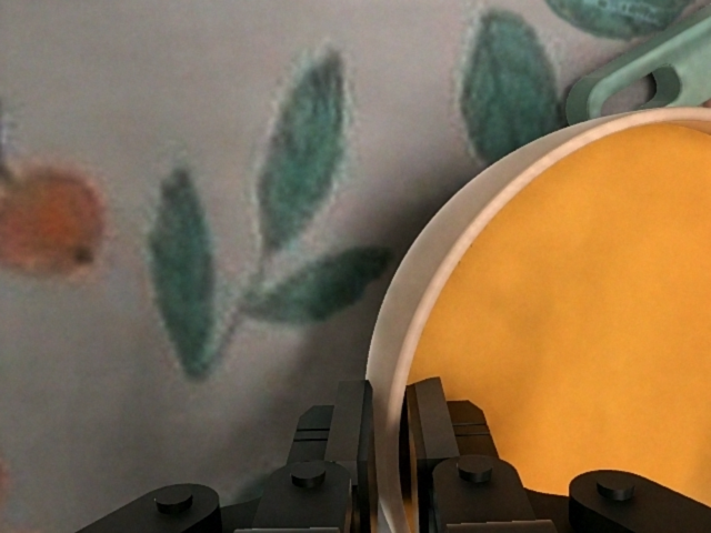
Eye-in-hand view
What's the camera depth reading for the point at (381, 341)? The depth of the point at (381, 341) is 150 mm.
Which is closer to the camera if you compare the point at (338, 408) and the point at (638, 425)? Weighing the point at (338, 408) against the point at (638, 425) for camera distance, the nearer is the point at (338, 408).
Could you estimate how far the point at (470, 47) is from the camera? In this image, the depth of the point at (470, 47) is roughly 196 mm.
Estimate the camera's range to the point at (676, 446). Measured from the camera, the point at (676, 446) is 188 mm away.
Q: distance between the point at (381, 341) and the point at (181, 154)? The estimated distance from the point at (181, 154) to the point at (381, 341) is 64 mm.
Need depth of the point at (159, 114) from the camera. The point at (159, 114) is at a depth of 174 mm.
